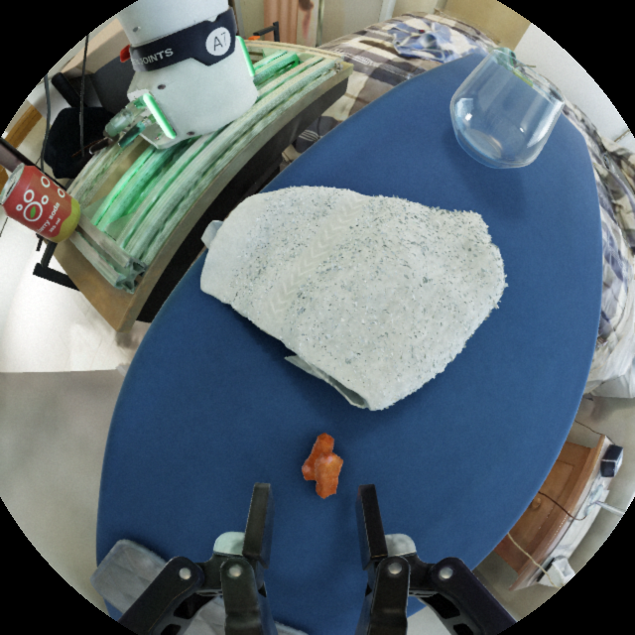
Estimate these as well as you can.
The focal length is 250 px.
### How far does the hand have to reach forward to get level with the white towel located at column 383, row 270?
3.1 cm.

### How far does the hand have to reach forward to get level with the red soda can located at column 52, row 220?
12.2 cm.

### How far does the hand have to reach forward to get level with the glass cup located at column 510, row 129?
8.3 cm.

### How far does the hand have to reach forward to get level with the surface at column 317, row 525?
0.5 cm.

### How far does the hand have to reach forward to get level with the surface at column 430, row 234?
4.0 cm.

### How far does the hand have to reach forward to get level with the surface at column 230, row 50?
16.3 cm.

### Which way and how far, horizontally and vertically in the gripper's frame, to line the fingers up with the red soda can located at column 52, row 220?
Left by 31.1 cm and up by 16.6 cm.

